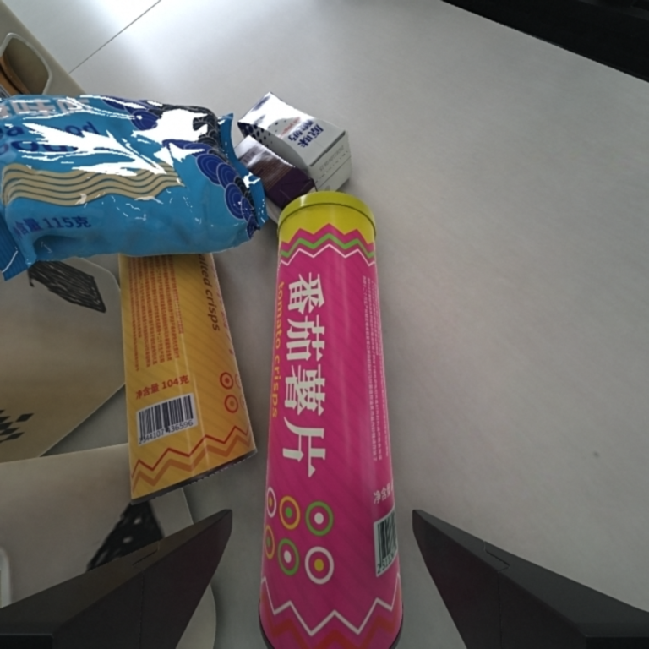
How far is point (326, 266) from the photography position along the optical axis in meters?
0.121

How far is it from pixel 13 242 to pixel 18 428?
5.87 inches

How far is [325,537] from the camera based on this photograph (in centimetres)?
9.0

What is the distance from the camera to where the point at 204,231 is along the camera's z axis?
140 millimetres

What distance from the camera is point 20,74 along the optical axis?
24.7 cm

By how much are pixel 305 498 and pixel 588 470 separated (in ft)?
0.515

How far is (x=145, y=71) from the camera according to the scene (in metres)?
0.377

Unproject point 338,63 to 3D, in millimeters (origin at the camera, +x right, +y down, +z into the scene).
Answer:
(16, -306, 268)

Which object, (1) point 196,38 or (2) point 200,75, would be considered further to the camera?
(1) point 196,38

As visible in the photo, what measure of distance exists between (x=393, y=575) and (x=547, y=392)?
0.433 ft

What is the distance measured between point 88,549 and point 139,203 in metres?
0.174

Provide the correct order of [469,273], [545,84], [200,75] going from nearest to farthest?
[469,273], [545,84], [200,75]

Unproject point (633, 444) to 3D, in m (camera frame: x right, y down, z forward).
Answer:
(0.168, 0.065, 0.125)

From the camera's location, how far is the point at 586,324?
0.473 feet

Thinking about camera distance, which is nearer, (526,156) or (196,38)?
(526,156)

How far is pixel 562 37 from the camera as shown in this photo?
245 millimetres

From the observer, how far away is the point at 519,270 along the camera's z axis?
0.162 meters
